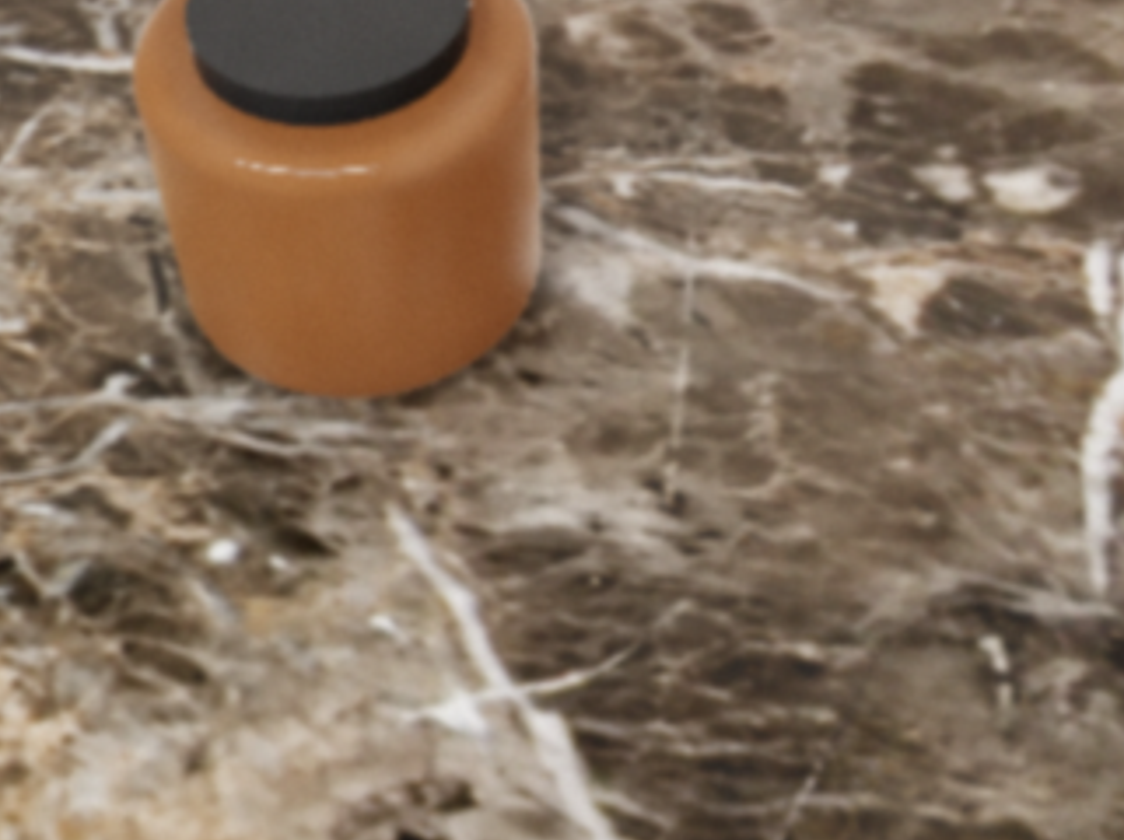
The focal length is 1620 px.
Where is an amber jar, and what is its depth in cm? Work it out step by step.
Location: (327, 246)
Edge pixels: (158, 192), (539, 147)
Span in the image = sqrt((539 - 158)^2 + (192 - 147)^2) = 384 px
Real span: about 6.0 cm
Distance = focal length * real span / span in the image = 1620 * 6.0 / 384 = 25.3 cm
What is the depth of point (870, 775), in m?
0.222
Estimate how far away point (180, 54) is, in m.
0.250
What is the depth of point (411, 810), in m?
0.222
